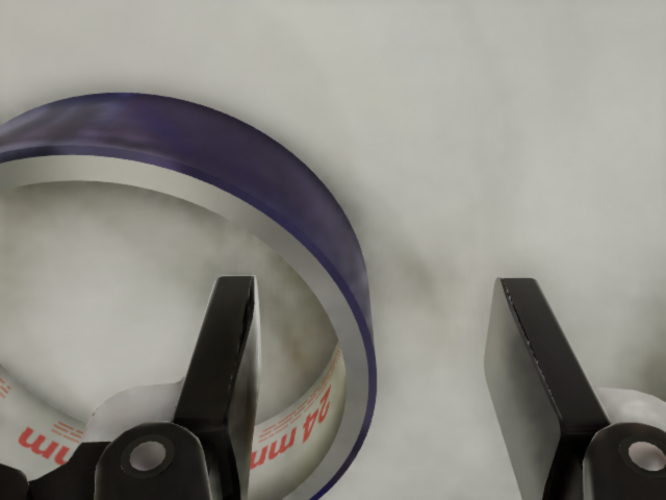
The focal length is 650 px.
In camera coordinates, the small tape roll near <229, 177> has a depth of 9.3 cm.
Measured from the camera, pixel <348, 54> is 10.7 cm away.
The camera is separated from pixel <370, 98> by 11.1 cm.
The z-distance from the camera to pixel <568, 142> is 11.5 cm.
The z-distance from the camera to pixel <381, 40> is 10.6 cm.
